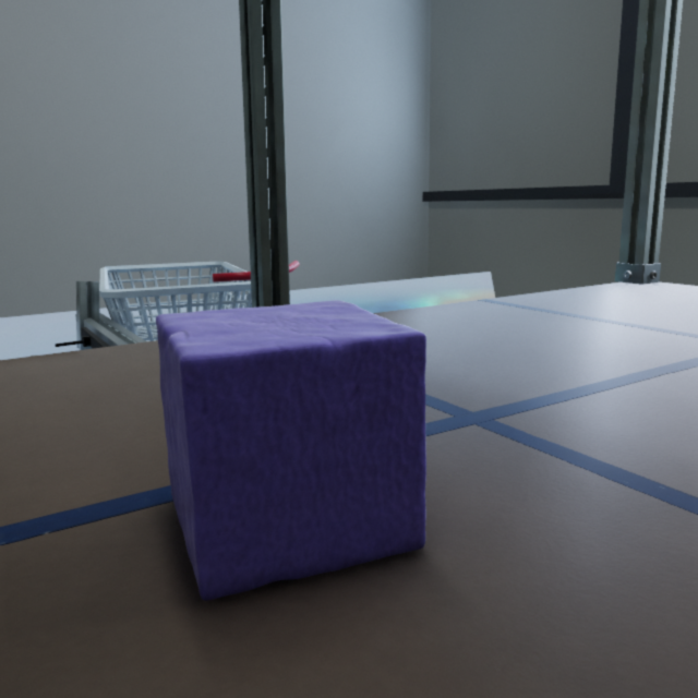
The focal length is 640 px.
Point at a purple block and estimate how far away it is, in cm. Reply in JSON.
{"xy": [312, 497], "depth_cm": 15.5}
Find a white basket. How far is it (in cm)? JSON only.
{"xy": [112, 293], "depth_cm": 64.1}
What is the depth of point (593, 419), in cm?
27.2
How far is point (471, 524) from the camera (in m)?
0.19
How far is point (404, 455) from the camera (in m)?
0.16
